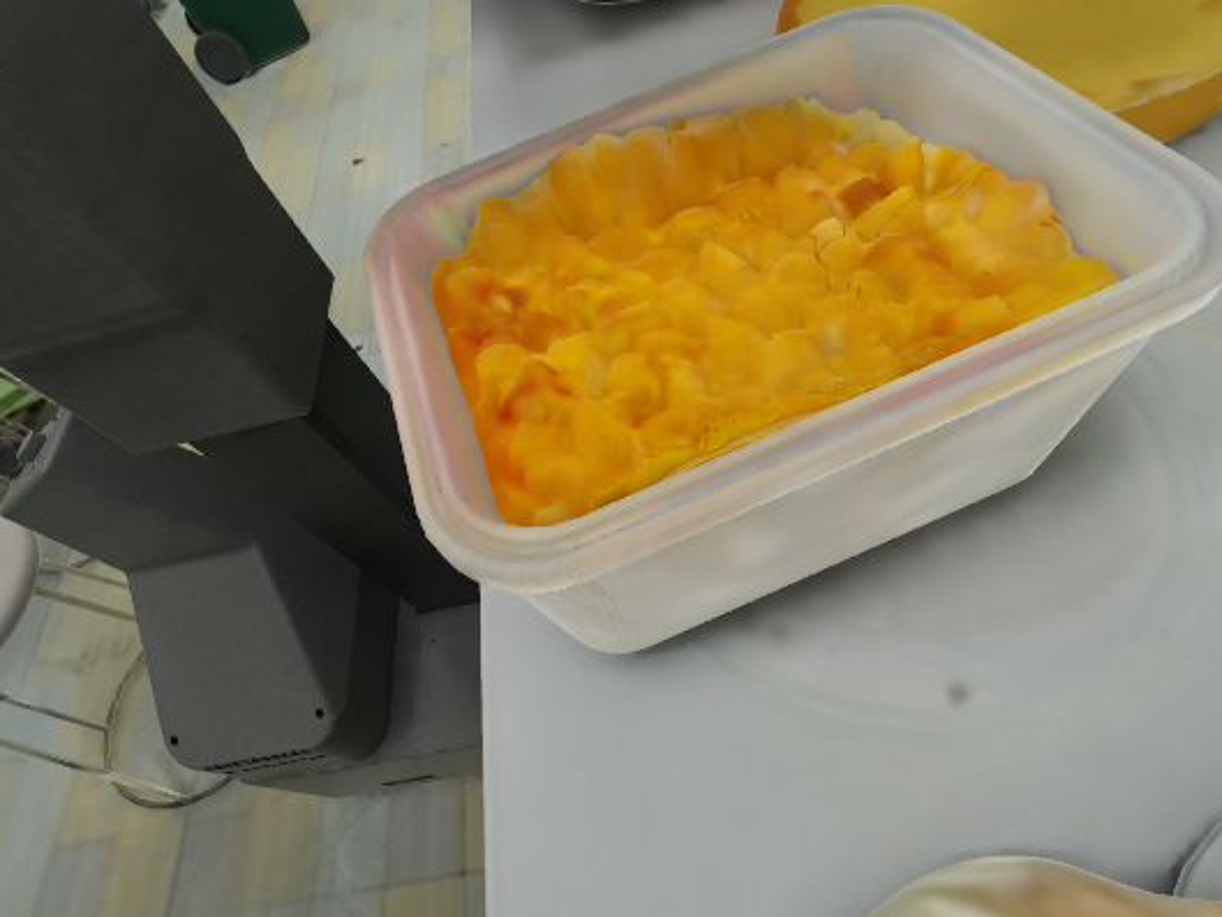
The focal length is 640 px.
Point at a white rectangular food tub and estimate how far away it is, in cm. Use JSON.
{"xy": [955, 403], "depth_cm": 13.8}
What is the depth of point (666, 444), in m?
0.16
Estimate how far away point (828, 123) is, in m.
0.23
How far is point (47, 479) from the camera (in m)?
0.58
